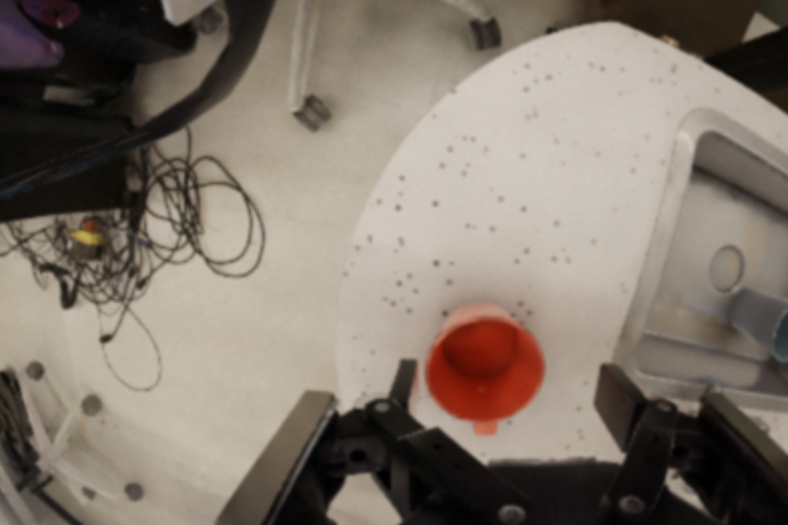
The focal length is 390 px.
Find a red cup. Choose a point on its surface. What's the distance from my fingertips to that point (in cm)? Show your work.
Where the fingertips would meet: at (507, 368), depth ≈ 16.7 cm
Red cup: at (504, 359), depth ≈ 21.8 cm
Ahead = object depth - fingertip depth = 21.8 - 16.7 = 5.1 cm
Right of the fingertips ≈ 0.7 cm
Down from the fingertips ≈ 0.4 cm
Total distance = √(ahead² + right² + down²) = √(5.1² + 0.7² + 0.4²) = 5.2 cm
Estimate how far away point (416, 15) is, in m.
0.626
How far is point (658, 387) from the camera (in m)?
0.226
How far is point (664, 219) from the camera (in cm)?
19.5
